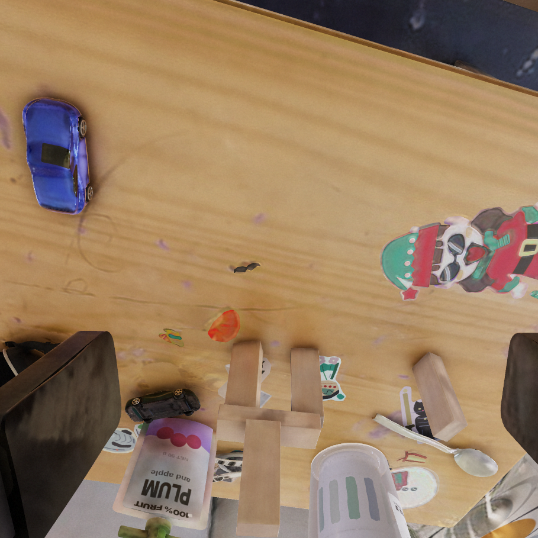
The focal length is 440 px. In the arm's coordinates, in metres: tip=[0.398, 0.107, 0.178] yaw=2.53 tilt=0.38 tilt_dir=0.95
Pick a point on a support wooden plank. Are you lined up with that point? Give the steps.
Support wooden plank: at (306, 367)
Spot straight below the gripper: (294, 119)
Error right in the image ≈ 0.013 m
Error up in the image ≈ -0.194 m
Image right, in the arm's axes = (cos(yaw), sin(yaw)) = (cos(2.53), sin(2.53)) = (-0.819, 0.574)
Image up, in the arm's axes = (-sin(yaw), cos(yaw)) = (-0.574, -0.819)
Move = error right * image right + error up * image up = 0.013 * (-0.819, 0.574) + (-0.194) * (-0.574, -0.819) = (0.101, 0.166) m
New position = tip + move = (0.398, 0.107) + (0.101, 0.166) = (0.499, 0.273) m
Distance to move = sqrt(0.101^2 + 0.166^2) = 0.194 m
Lined up (within 0.02 m)? 0.194 >= 0.02, so no
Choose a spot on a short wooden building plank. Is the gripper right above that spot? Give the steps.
Short wooden building plank: at (267, 465)
Spot straight below the gripper: (294, 119)
Error right in the image ≈ -0.015 m
Error up in the image ≈ -0.178 m
Image right, in the arm's axes = (cos(yaw), sin(yaw)) = (cos(2.53), sin(2.53)) = (-0.819, 0.574)
Image up, in the arm's axes = (-sin(yaw), cos(yaw)) = (-0.574, -0.819)
Move = error right * image right + error up * image up = -0.015 * (-0.819, 0.574) + (-0.178) * (-0.574, -0.819) = (0.114, 0.137) m
New position = tip + move = (0.398, 0.107) + (0.114, 0.137) = (0.512, 0.244) m
Distance to move = sqrt(0.114^2 + 0.137^2) = 0.178 m
Lined up (within 0.02 m)? 0.178 >= 0.02, so no
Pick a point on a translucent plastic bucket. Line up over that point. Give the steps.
Translucent plastic bucket: at (367, 530)
Spot straight below the gripper: (294, 119)
Error right in the image ≈ 0.068 m
Error up in the image ≈ -0.322 m
Image right, in the arm's axes = (cos(yaw), sin(yaw)) = (cos(2.53), sin(2.53)) = (-0.819, 0.574)
Image up, in the arm's axes = (-sin(yaw), cos(yaw)) = (-0.574, -0.819)
Move = error right * image right + error up * image up = 0.068 * (-0.819, 0.574) + (-0.322) * (-0.574, -0.819) = (0.129, 0.303) m
New position = tip + move = (0.398, 0.107) + (0.129, 0.303) = (0.527, 0.410) m
Distance to move = sqrt(0.129^2 + 0.303^2) = 0.329 m
Lined up before the move (within 0.02 m)? 0.329 >= 0.02, so no
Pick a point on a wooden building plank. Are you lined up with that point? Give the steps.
Wooden building plank: at (443, 402)
Spot straight below the gripper: (294, 119)
Error right in the image ≈ 0.123 m
Error up in the image ≈ -0.201 m
Image right, in the arm's axes = (cos(yaw), sin(yaw)) = (cos(2.53), sin(2.53)) = (-0.819, 0.574)
Image up, in the arm's axes = (-sin(yaw), cos(yaw)) = (-0.574, -0.819)
Move = error right * image right + error up * image up = 0.123 * (-0.819, 0.574) + (-0.201) * (-0.574, -0.819) = (0.015, 0.235) m
New position = tip + move = (0.398, 0.107) + (0.015, 0.235) = (0.413, 0.342) m
Distance to move = sqrt(0.015^2 + 0.235^2) = 0.235 m
Lined up (within 0.02 m)? 0.235 >= 0.02, so no
